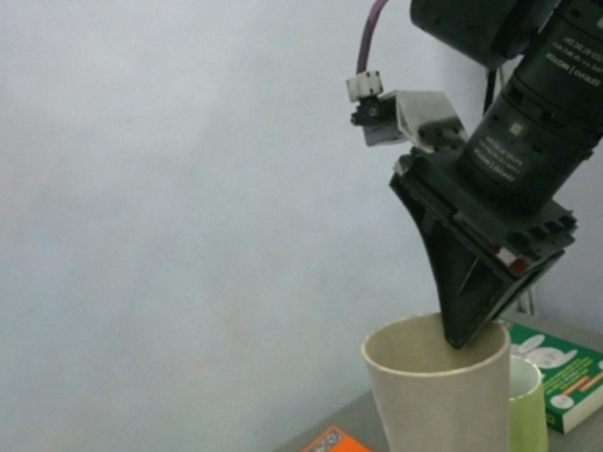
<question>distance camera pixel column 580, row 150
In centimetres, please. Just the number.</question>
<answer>24.7</answer>
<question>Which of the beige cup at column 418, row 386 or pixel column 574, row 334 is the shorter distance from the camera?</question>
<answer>beige cup at column 418, row 386</answer>
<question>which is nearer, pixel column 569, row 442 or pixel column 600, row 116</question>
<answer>pixel column 600, row 116</answer>
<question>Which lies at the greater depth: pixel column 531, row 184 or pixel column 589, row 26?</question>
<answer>pixel column 531, row 184</answer>
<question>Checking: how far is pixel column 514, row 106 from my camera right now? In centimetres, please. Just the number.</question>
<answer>25.1</answer>
